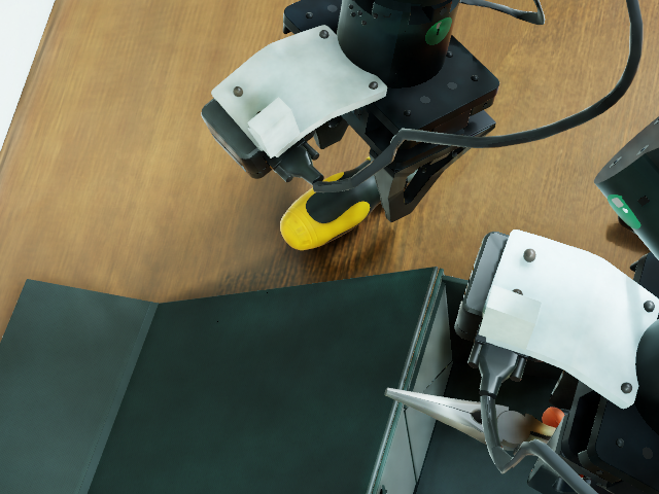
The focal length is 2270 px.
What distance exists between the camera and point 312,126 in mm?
1110

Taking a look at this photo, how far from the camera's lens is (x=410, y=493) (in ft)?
3.68

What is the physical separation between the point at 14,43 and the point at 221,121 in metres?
0.22

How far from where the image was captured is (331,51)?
1134 mm

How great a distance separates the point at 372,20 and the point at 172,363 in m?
0.21

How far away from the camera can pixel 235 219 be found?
1.24m

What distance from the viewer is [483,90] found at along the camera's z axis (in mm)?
1140

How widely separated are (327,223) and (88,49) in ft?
0.70

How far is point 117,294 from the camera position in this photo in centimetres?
122.4

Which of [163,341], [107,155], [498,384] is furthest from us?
[107,155]

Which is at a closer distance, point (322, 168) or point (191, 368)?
point (191, 368)

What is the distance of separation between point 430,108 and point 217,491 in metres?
0.22

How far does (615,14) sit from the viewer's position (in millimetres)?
1292

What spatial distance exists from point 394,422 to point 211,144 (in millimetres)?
271

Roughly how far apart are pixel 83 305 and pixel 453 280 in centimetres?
22.3

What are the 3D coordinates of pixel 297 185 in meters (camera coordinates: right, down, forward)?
(-0.018, -0.034, 1.251)

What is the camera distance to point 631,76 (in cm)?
97.0

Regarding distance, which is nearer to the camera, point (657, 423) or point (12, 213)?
point (657, 423)

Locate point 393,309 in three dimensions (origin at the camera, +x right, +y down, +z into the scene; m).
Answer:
(0.031, 0.030, 1.108)

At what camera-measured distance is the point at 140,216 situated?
125.2 centimetres

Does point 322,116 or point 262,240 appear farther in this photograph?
point 262,240

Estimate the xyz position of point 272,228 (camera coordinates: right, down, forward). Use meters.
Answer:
(-0.031, -0.010, 1.236)

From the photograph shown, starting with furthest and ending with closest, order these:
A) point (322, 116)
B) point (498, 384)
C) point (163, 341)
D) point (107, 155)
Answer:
point (107, 155), point (163, 341), point (322, 116), point (498, 384)
